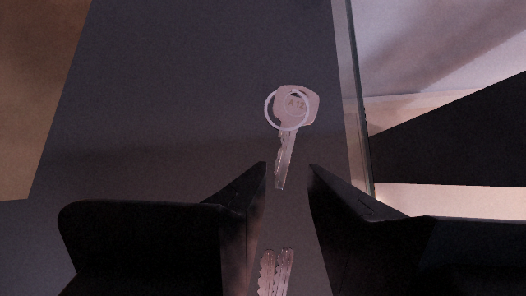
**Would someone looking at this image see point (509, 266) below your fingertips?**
Yes.

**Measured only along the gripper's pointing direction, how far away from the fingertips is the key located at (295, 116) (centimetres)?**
Still 2.4 centimetres.

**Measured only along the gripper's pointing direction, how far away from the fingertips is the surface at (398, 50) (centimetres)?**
Still 35.7 centimetres.

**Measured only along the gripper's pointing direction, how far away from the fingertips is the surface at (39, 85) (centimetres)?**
Still 2.2 centimetres.

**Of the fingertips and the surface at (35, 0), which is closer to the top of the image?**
The surface at (35, 0) is nearer the top of the image than the fingertips.

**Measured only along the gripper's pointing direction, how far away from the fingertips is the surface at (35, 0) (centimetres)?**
Still 3.0 centimetres.

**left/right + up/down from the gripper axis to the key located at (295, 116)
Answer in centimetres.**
Shift 0.5 centimetres right and 2.3 centimetres up.

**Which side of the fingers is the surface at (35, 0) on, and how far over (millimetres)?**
It comes to 129 millimetres left.

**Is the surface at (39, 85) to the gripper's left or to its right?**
The answer is left.

